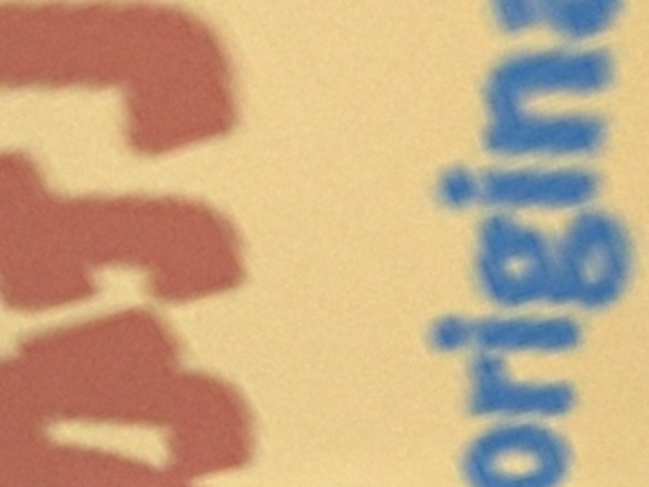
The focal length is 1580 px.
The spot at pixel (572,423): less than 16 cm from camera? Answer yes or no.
yes
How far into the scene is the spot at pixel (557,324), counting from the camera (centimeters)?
around 6.2 cm
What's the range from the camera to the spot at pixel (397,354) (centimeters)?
around 6.3 cm
